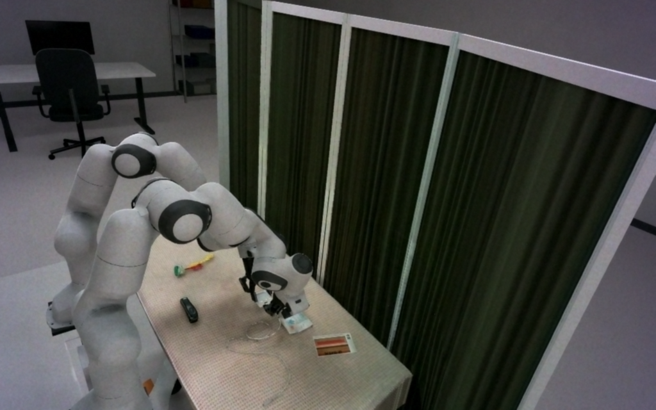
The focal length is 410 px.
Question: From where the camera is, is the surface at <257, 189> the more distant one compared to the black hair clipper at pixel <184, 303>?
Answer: Yes

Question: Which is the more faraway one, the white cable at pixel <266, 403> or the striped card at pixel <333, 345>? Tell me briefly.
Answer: The striped card is deeper.

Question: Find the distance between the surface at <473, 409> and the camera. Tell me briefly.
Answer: That's 1.07 m.

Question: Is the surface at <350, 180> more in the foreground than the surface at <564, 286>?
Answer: No

